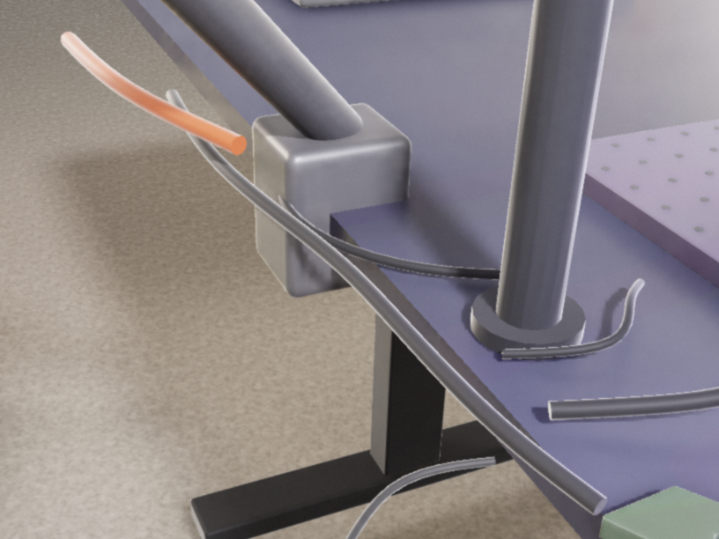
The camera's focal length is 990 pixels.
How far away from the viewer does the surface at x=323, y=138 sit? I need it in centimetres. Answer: 50.4 centimeters
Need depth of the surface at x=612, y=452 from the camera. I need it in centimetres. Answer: 35.3 centimeters
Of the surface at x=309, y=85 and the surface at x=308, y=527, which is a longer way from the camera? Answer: the surface at x=308, y=527
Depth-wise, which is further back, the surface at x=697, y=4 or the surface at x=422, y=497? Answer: the surface at x=422, y=497
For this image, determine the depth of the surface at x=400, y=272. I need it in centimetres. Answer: 46.2 centimeters
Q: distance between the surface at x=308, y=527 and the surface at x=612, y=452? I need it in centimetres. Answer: 102.3 centimeters
